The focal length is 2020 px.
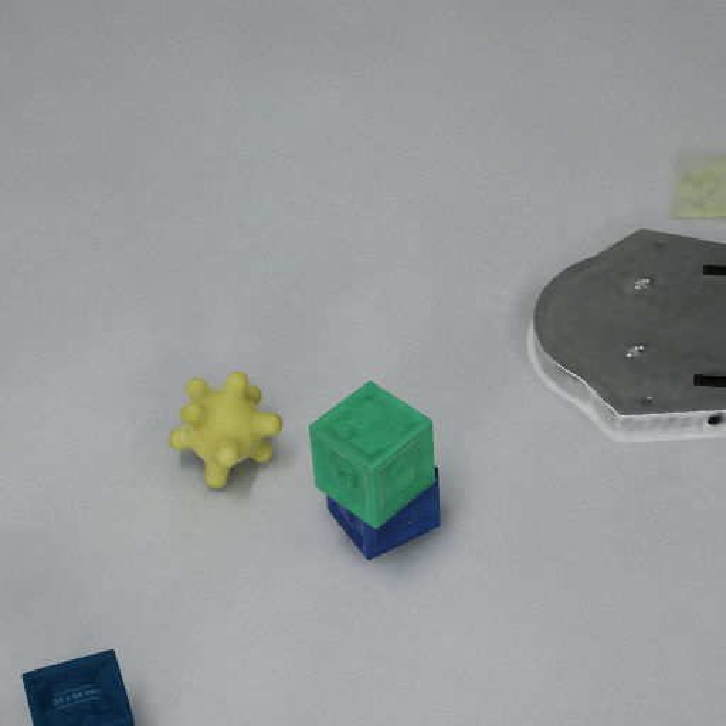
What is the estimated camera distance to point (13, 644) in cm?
123.4

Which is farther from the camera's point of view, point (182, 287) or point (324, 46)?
point (324, 46)

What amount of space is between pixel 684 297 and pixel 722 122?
23.3cm

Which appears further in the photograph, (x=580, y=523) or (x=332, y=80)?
(x=332, y=80)

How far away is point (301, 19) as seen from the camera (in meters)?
1.713

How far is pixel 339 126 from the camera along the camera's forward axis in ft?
5.246

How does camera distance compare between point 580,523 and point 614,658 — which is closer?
point 614,658

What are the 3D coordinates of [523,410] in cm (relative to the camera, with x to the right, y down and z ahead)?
(10.8, 3.2, 135.6)

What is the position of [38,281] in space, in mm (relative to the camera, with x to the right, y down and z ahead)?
(-237, -60, 1482)

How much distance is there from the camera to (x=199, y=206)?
1.536m

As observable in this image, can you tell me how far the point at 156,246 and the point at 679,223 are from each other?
387mm

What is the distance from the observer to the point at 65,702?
3.710 ft

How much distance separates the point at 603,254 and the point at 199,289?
11.48 inches

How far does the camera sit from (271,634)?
1.228m

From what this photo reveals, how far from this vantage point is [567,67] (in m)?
1.640

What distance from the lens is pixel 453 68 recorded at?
5.407ft

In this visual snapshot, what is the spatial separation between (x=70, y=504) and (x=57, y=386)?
114 millimetres
